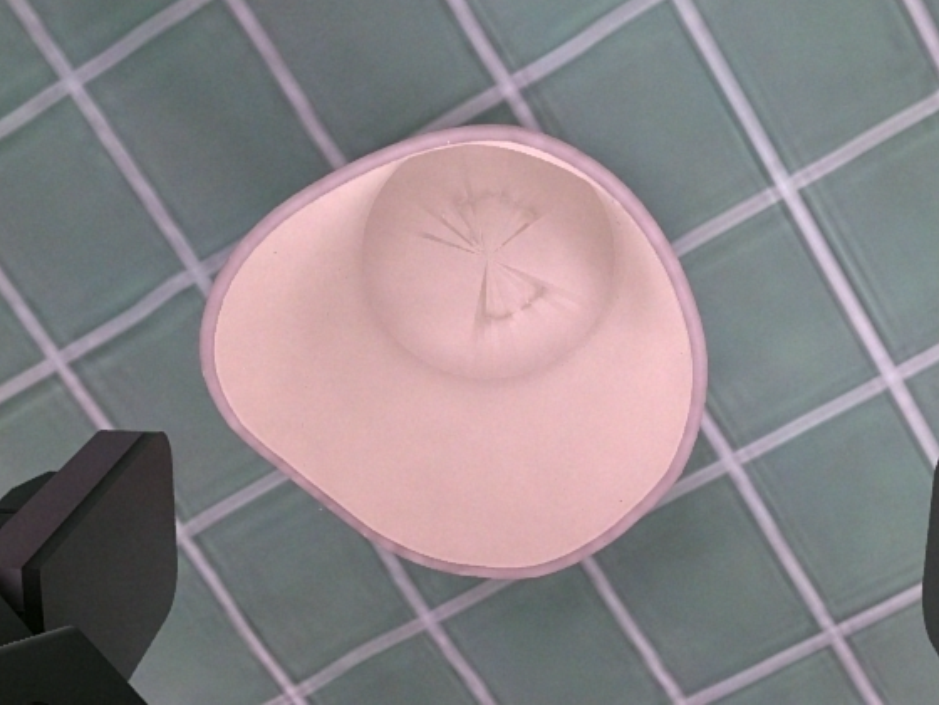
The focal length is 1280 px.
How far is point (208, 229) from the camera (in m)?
0.27
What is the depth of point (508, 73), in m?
0.26
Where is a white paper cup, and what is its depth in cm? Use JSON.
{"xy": [515, 405], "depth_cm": 25.4}
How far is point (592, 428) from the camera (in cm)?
22.4
